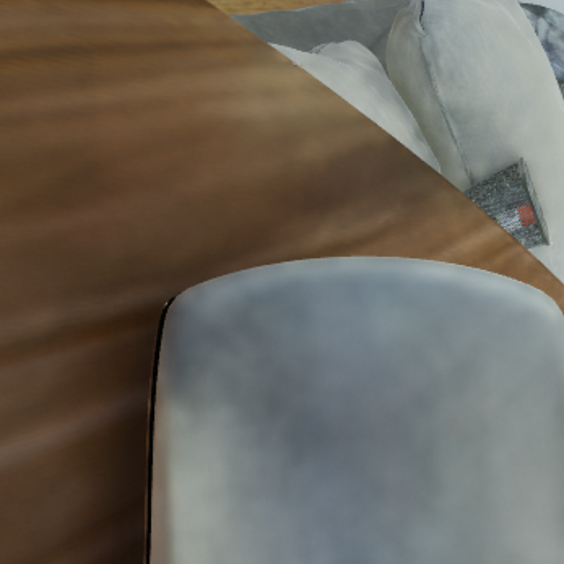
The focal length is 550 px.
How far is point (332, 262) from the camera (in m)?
0.077
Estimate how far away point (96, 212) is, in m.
0.097
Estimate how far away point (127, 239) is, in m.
0.100
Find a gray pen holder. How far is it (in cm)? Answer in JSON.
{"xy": [522, 163], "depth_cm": 67.5}
